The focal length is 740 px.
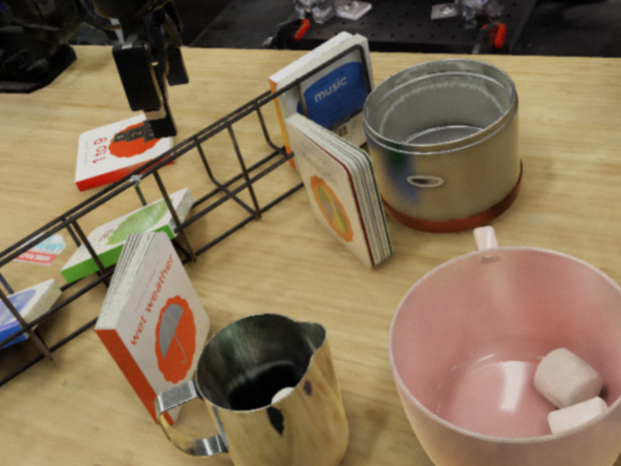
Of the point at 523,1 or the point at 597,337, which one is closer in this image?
the point at 597,337

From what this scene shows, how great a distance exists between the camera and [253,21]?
3.385 feet

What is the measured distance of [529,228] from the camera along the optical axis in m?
0.55

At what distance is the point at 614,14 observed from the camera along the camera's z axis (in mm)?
841

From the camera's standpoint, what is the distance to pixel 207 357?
430mm

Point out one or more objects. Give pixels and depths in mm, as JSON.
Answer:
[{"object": "round metal container", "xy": [469, 129], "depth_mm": 615}, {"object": "silver metal pitcher", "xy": [313, 449], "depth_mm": 421}, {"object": "black rack", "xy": [153, 170], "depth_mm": 530}, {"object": "white marshmallow", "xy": [563, 377], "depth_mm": 417}, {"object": "white book", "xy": [159, 310], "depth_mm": 483}]

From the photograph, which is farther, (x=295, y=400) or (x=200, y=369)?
(x=200, y=369)

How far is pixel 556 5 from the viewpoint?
881mm

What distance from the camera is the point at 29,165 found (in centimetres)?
79.7

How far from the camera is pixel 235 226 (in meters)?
0.63

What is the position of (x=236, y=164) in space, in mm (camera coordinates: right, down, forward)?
(-71, -66, 706)

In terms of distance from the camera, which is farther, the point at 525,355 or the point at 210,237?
the point at 210,237

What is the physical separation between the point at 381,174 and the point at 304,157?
6.0cm

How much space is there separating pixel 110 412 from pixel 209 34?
0.66m

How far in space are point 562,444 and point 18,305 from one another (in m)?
0.42

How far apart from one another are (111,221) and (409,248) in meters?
0.27

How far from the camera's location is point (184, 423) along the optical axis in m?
0.50

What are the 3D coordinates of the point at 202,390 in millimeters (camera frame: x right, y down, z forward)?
(-61, 89, 416)
